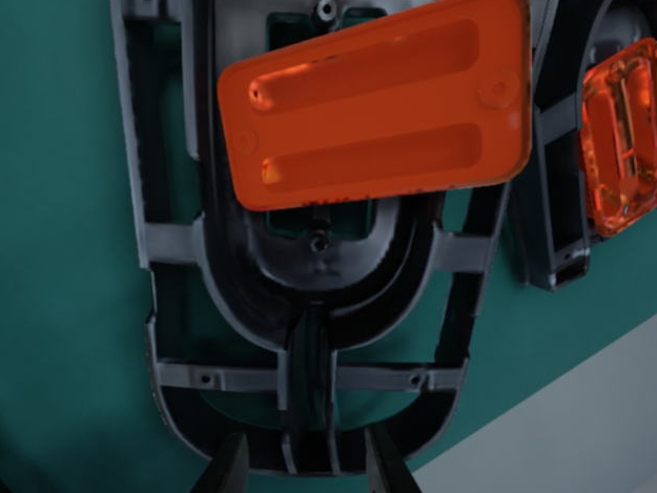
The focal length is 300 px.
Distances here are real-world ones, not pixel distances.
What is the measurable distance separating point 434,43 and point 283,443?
0.118 m

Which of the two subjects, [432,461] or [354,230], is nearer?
[354,230]

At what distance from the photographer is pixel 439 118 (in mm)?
63

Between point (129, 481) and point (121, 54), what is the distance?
0.150 m

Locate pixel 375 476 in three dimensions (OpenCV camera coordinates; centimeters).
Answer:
(1.2, 5.8, 7.5)

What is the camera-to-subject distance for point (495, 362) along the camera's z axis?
0.507 ft

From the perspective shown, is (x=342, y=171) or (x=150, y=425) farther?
(x=150, y=425)

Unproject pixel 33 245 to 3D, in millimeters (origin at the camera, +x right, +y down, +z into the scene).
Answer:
(-89, 0, 88)

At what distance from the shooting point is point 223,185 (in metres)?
0.087

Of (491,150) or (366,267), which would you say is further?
(366,267)

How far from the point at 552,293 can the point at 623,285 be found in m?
0.051

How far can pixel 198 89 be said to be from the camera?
6.9 cm

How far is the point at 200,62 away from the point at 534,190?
0.112m

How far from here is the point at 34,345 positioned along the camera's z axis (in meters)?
0.095

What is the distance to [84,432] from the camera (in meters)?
0.107

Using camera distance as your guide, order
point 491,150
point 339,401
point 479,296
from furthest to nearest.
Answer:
point 339,401
point 479,296
point 491,150

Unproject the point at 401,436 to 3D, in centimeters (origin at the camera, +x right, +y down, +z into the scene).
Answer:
(2.6, 7.0, 10.8)

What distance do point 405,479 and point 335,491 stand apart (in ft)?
0.349

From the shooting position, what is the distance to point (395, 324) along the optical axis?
0.083 metres

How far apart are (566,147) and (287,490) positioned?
0.186 meters

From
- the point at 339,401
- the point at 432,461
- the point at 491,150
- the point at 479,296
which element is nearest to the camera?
the point at 491,150

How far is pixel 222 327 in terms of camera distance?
0.110 metres

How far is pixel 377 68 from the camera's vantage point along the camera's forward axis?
0.071 meters
